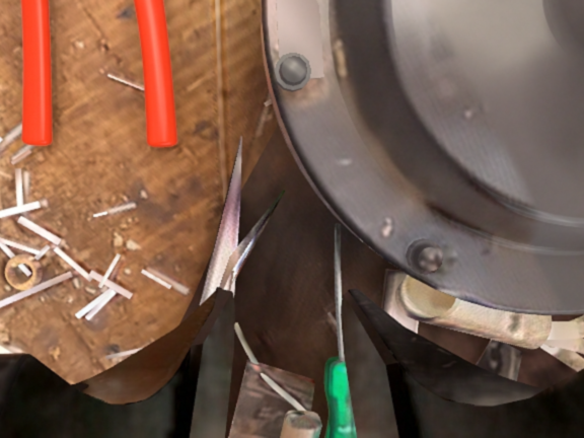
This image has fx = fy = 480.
The distance of the steel scissors at (x=219, y=275) from the small yellowish ring at (x=33, y=282) is about 7.3 cm.
The depth of the orange handled wire cutters at (x=156, y=93) is 17.9 cm.
The camera is separated from the small yellowish ring at (x=33, y=282) by 18.4 cm.
Ranking the surface at (x=94, y=380) and the steel scissors at (x=219, y=275) by depth, the farther comes out as the steel scissors at (x=219, y=275).
The 3D distance between the orange handled wire cutters at (x=156, y=93) and the surface at (x=164, y=78) comes to 0.7 cm.
The z-distance from the camera to the surface at (x=538, y=336) is 18.9 cm.
The distance from the camera to the surface at (x=299, y=130) is 14.1 cm.
